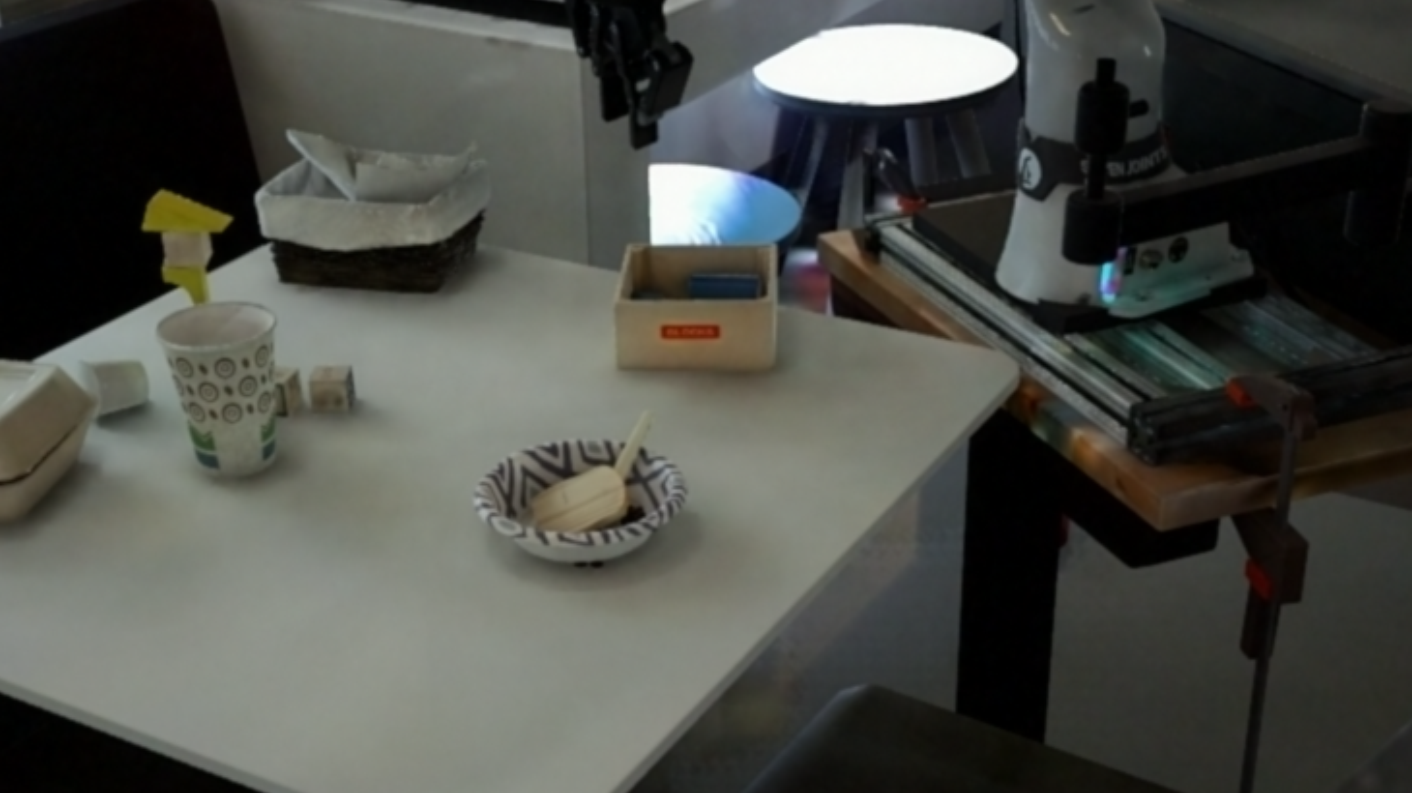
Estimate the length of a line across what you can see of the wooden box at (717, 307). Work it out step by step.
Actual size ≈ 13.6 cm
Edges: (613, 307), (777, 307)
Apparent size = 777 − 613 = 164 px
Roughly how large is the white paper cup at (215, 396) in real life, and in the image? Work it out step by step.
Actual size ≈ 13.3 cm
Edges: (215, 302), (215, 475)
Apparent size = 475 − 302 = 173 px
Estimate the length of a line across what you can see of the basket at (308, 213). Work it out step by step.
Actual size ≈ 20.2 cm
Edges: (261, 227), (481, 225)
Apparent size = √((481 − 261)² + (227 − 225)²) = 220 px
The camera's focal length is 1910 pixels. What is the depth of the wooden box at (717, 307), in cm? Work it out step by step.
Depth = focal length × actual size / apparent size = 1910 × 13.6 / 164 = 158.4 cm
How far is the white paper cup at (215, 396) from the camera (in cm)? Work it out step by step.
Depth = focal length × actual size / apparent size = 1910 × 13.3 / 173 = 146.8 cm
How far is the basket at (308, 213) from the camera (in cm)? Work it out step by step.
Depth = focal length × actual size / apparent size = 1910 × 20.2 / 220 = 175.4 cm
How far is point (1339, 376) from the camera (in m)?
1.524
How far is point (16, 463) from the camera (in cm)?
136.8
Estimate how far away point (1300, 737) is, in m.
2.349
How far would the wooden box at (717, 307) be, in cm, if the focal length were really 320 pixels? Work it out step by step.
Depth = focal length × actual size / apparent size = 320 × 13.6 / 164 = 26.5 cm
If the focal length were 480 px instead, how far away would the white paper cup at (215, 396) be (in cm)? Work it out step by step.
Depth = focal length × actual size / apparent size = 480 × 13.3 / 173 = 36.9 cm
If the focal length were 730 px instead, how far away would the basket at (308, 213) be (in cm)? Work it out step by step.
Depth = focal length × actual size / apparent size = 730 × 20.2 / 220 = 67.0 cm
